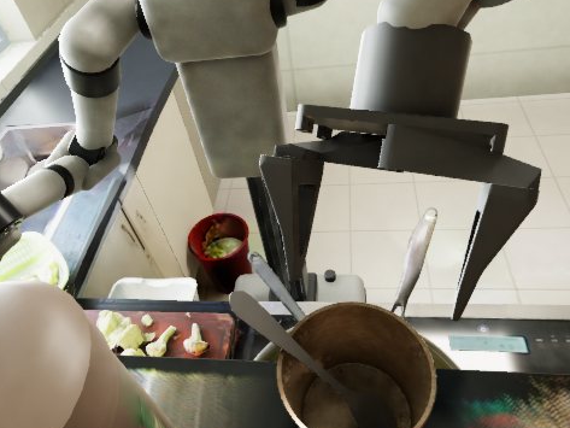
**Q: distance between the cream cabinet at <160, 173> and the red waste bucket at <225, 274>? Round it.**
Approximately 0.5 metres.

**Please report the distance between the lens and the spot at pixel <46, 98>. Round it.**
1.6 metres, roughly.

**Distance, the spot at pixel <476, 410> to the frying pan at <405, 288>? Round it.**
It's about 0.4 metres.

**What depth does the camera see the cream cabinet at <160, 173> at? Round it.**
The cream cabinet at <160, 173> sits about 1.5 metres away.

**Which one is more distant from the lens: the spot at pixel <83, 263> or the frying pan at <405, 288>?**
It's the spot at pixel <83, 263>.

